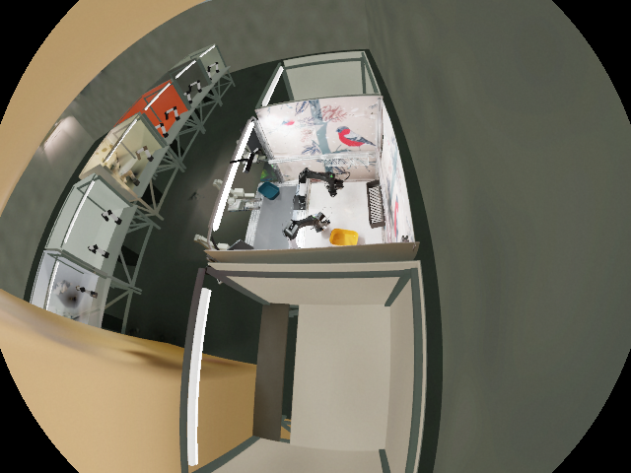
Compute the depth of the dark grey basket at x=368, y=186 in camera coordinates.
1.87 metres.
Give an estimate of the distance between the dark grey basket at x=368, y=186 and pixel x=368, y=125.
0.54 metres.
Order pixel x=388, y=251 and pixel x=360, y=167 by distance to the camera: which is closest?
Pixel x=388, y=251.
Nearer to camera: pixel x=371, y=133, or pixel x=294, y=166?
Pixel x=371, y=133.
Give the depth of pixel x=368, y=125 relative to the camera.
1.77 metres.
Checking: how far is pixel x=245, y=246 from my camera right now?
1.53 metres.
